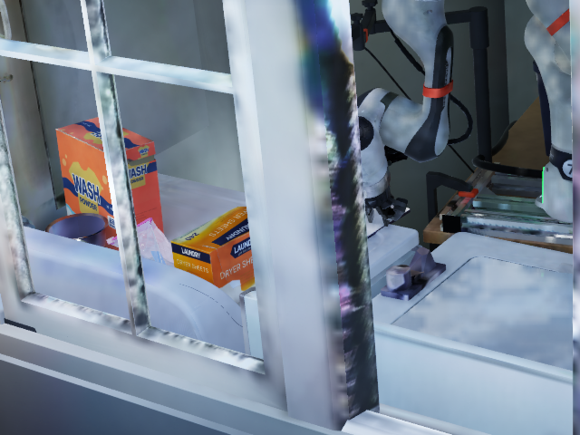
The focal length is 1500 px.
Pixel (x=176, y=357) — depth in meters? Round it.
2.2
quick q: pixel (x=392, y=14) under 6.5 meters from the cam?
Yes.
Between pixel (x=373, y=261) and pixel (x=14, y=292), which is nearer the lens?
pixel (x=14, y=292)
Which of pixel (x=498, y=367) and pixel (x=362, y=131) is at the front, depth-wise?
pixel (x=498, y=367)
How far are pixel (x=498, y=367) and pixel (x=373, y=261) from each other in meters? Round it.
0.8
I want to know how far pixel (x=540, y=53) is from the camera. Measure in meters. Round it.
2.8
